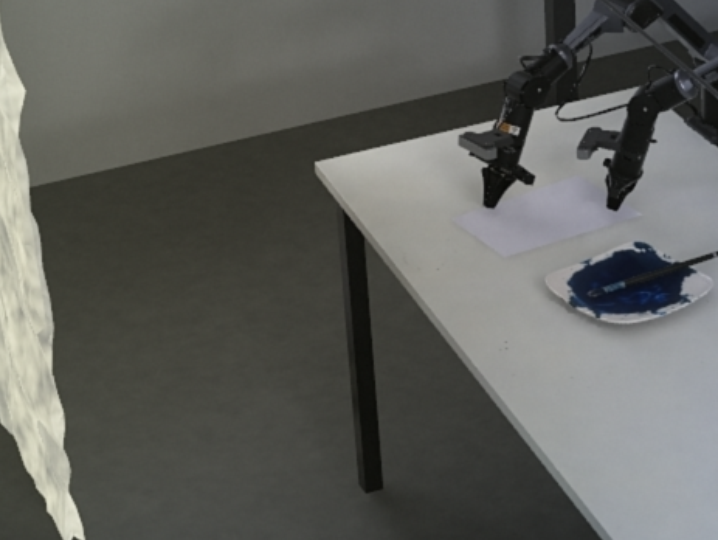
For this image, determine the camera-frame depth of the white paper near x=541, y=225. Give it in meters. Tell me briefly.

About 4.73 m from the camera.

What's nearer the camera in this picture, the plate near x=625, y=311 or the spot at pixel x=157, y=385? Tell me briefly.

The closer one is the plate near x=625, y=311.

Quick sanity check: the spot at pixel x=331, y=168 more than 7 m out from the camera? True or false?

false

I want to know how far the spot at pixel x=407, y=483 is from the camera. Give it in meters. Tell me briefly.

Approximately 5.37 m.

